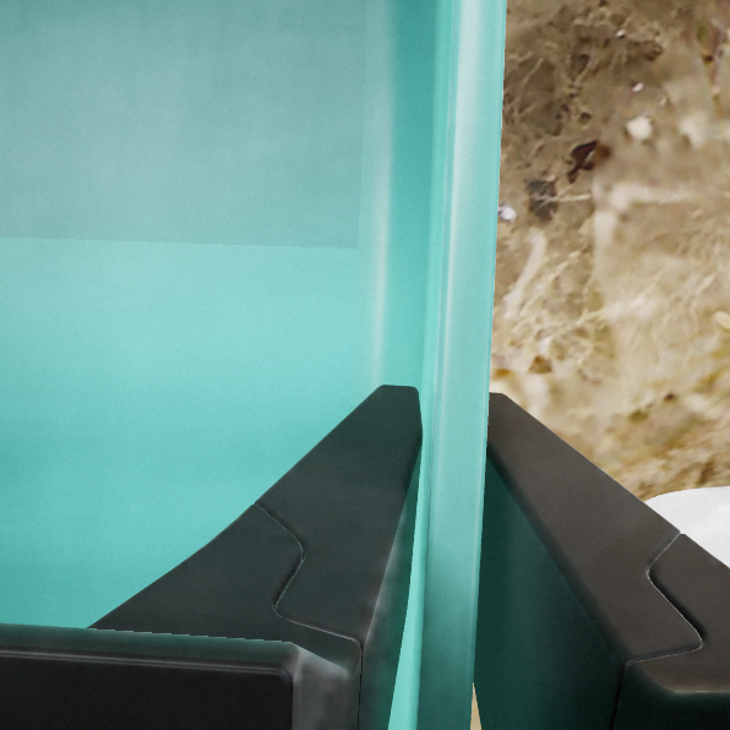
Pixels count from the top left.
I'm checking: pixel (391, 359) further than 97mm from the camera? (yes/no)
yes
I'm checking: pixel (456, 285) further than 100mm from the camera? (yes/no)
no
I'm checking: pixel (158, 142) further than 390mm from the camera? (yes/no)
no
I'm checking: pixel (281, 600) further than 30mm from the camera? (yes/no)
yes
